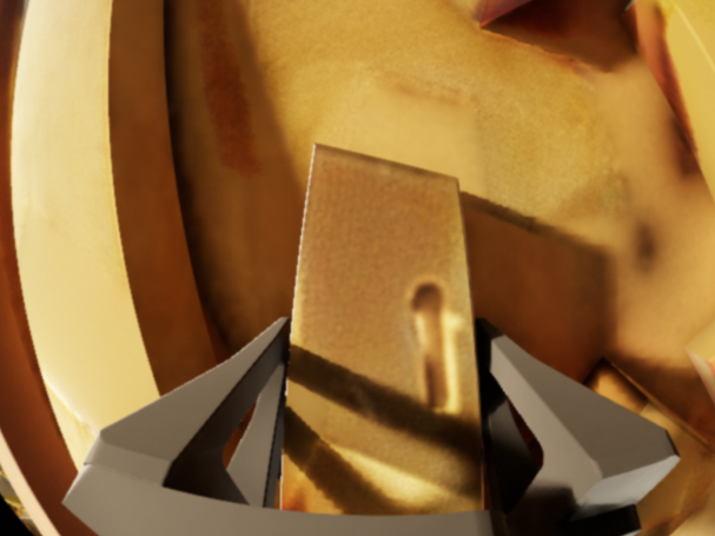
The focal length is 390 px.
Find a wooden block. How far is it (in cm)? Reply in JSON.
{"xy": [376, 311], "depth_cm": 10.2}
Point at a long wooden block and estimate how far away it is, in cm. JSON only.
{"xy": [84, 144], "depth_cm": 11.4}
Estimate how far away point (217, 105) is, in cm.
15.6
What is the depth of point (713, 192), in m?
0.131
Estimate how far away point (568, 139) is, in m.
0.140
